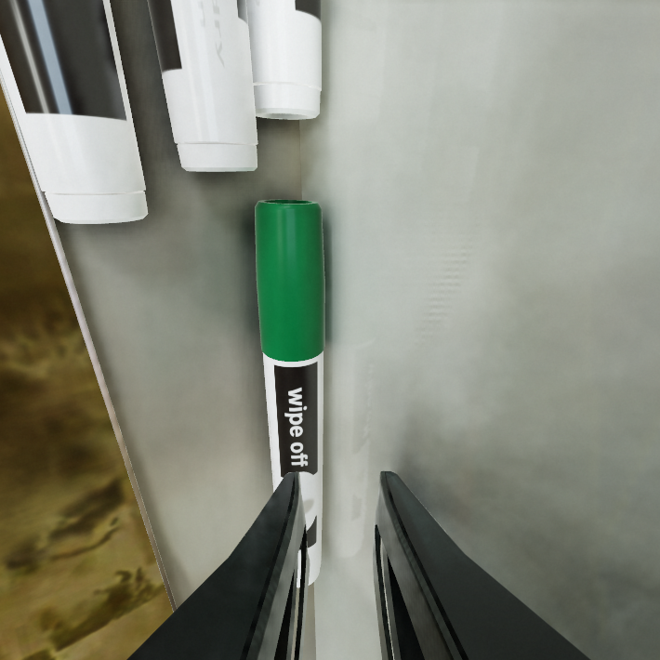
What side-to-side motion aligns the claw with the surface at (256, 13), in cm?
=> Left by 1.4 centimeters
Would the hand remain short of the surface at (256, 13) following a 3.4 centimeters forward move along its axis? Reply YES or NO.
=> NO
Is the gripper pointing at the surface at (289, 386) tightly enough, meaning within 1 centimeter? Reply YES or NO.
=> NO
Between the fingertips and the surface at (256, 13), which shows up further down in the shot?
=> The fingertips
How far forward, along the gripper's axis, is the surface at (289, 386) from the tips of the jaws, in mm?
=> 20 millimeters
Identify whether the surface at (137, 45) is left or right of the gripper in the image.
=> Left
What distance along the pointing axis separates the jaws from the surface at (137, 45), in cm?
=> 2.2 centimeters
